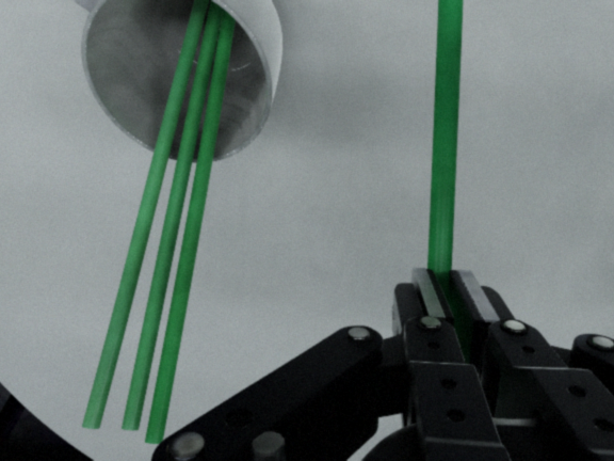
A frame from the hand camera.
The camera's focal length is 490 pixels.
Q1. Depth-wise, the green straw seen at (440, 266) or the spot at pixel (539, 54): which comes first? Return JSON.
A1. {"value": "green straw seen at (440, 266)"}

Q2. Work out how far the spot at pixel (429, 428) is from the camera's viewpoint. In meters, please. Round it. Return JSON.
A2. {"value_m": 0.08}

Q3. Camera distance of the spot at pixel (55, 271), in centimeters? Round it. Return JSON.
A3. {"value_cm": 48}

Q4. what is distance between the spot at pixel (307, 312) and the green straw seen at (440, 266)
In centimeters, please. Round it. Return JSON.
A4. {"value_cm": 33}

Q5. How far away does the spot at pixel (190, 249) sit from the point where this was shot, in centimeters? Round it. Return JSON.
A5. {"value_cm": 24}

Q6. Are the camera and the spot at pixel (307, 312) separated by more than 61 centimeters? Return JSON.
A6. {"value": false}

